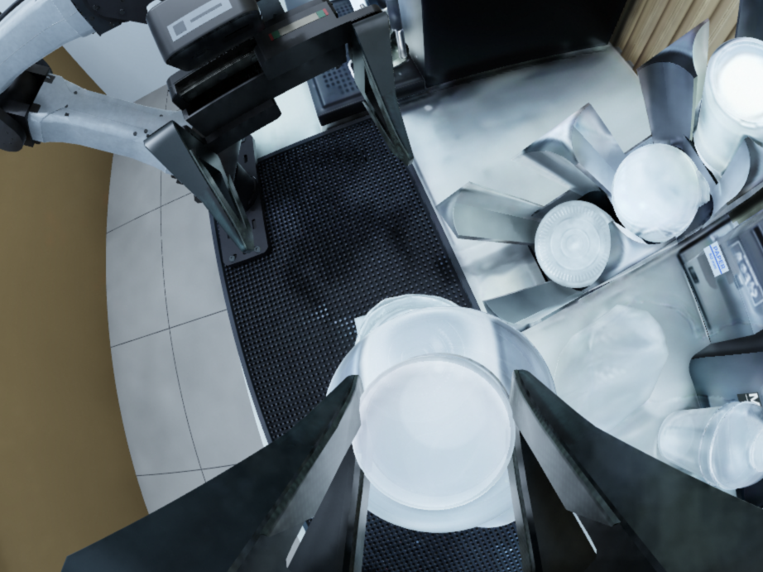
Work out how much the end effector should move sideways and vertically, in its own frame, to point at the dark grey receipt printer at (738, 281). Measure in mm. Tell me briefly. Go 369 mm right and 105 mm down.
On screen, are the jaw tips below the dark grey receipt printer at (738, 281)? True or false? True.
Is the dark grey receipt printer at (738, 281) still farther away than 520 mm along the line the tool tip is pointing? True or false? False
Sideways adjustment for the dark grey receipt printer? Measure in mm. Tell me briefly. Around 369 mm right.
